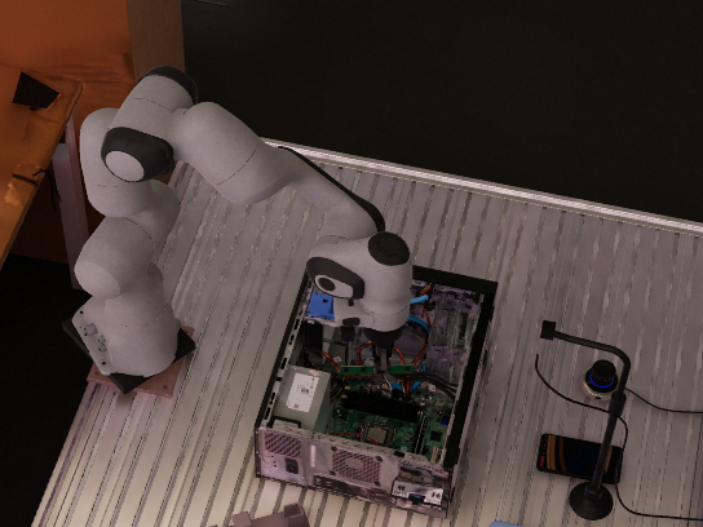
(1) From the camera's point of view, how much farther is point x=277, y=116 than the knob at x=593, y=379? (in m) Digits only.
Solution: 1.49
(2) Which sits further from the lens, point x=562, y=475 or point x=591, y=106?
Solution: point x=591, y=106
(3) What is the distance between the camera and point x=627, y=474? (in m) Digits only.
Solution: 3.27
(4) Which object lies further away from the lens, point x=494, y=367 or point x=300, y=136?
Solution: point x=300, y=136
(5) Estimate how far point x=277, y=116 lies from the knob at x=593, y=379 in the physical scene. (in m) Digits only.
Solution: 1.75
